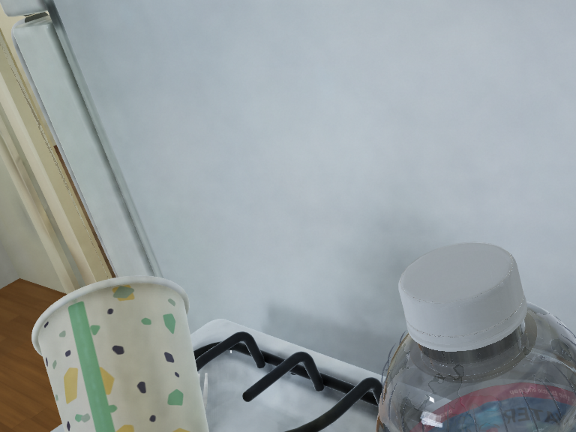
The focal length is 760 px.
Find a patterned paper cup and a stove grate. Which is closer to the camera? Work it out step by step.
Patterned paper cup: at (137, 325), depth: about 38.3 cm
Stove grate: at (253, 350), depth: about 50.3 cm
Comparison: 38.3 < 50.3
Answer: patterned paper cup
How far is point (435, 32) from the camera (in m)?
0.375
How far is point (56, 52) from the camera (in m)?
0.634
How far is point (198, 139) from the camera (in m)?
0.558
